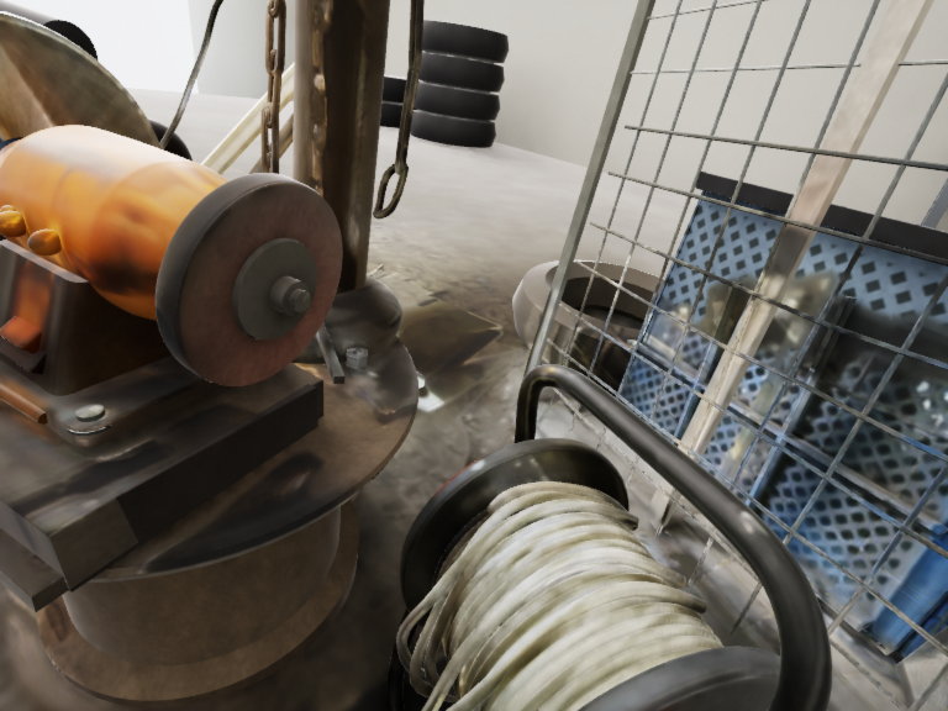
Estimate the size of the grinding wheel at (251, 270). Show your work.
Actual size ~ 11.3 cm
Opposite edges: (199, 376), (296, 181)
Size in pixels = sqrt((296 - 199)**2 + (376 - 181)**2) = 218 px
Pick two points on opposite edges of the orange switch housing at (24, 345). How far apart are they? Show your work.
Actual size ~ 2.4 cm
Opposite edges: (14, 361), (37, 327)
Size in pixels = sqrt((37 - 14)**2 + (361 - 327)**2) = 41 px
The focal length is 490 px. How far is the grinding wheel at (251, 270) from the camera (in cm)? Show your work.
Depth = focal length * actual size / size in pixels = 490 * 11.3 / 218 = 25.4 cm
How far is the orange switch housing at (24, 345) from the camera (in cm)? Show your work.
Depth = focal length * actual size / size in pixels = 490 * 2.4 / 41 = 28.7 cm
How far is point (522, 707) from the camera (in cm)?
28.9
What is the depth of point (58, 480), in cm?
25.8
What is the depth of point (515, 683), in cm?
29.8
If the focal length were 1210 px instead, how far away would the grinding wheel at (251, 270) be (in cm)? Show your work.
Depth = focal length * actual size / size in pixels = 1210 * 11.3 / 218 = 62.7 cm
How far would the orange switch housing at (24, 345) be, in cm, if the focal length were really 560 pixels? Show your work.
Depth = focal length * actual size / size in pixels = 560 * 2.4 / 41 = 32.8 cm
